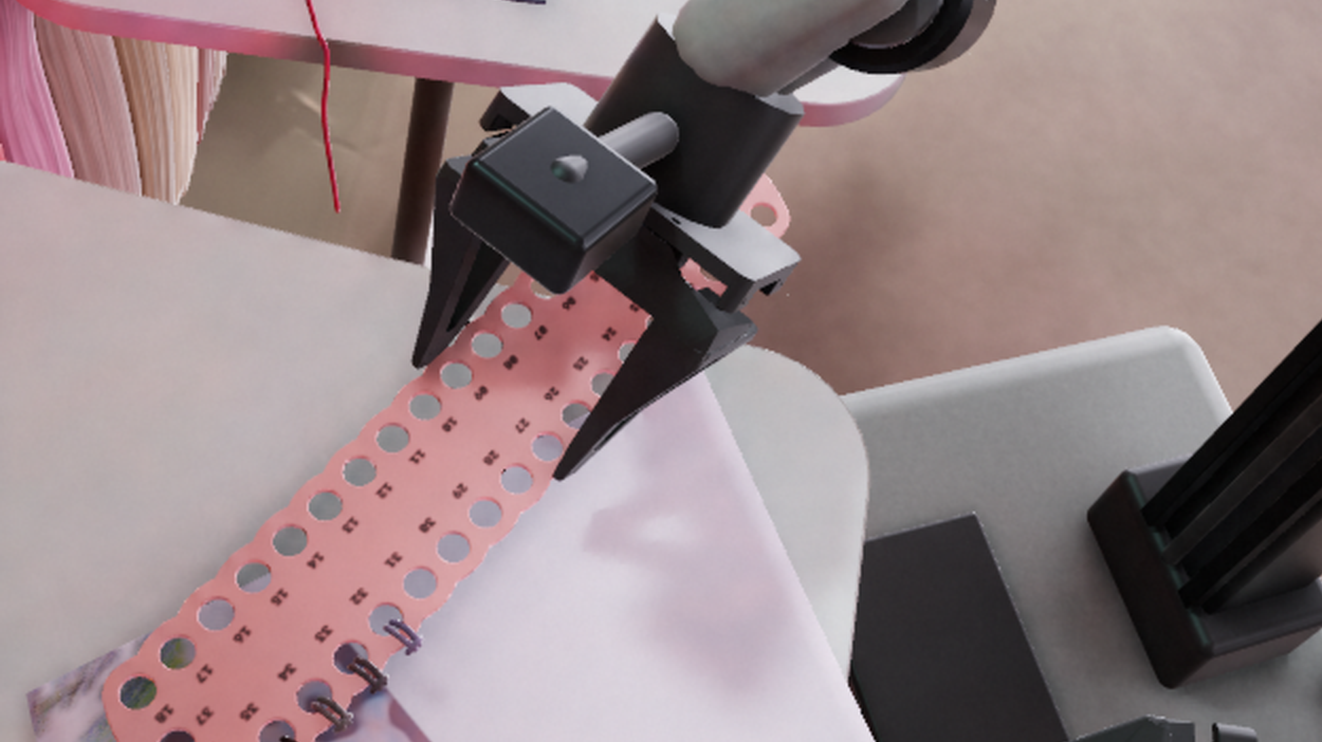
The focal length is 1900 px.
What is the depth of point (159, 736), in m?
0.561
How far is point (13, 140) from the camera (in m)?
0.824
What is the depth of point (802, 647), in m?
0.652
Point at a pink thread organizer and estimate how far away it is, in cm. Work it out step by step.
Location: (221, 683)
Endpoints: (316, 475), (442, 604)
Apparent span = sqrt((442 - 316)**2 + (604 - 475)**2) = 180 px
Actual span ~ 5.9 cm
Depth = focal length * actual span / apparent span = 1900 * 5.9 / 180 = 62.3 cm
